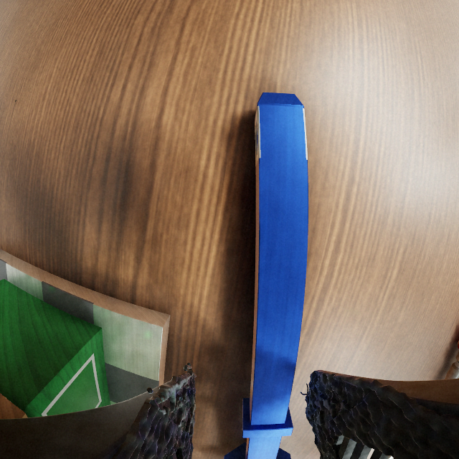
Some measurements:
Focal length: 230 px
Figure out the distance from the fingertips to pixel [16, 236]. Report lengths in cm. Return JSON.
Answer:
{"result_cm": 13.1}
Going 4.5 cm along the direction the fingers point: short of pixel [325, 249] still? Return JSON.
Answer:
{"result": false}
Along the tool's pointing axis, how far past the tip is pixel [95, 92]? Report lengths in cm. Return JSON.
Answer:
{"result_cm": 1.0}
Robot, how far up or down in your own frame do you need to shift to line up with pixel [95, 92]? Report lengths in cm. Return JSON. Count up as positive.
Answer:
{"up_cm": 10.9}
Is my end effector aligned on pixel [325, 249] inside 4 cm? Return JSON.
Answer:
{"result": false}
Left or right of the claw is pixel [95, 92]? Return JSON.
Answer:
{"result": "left"}
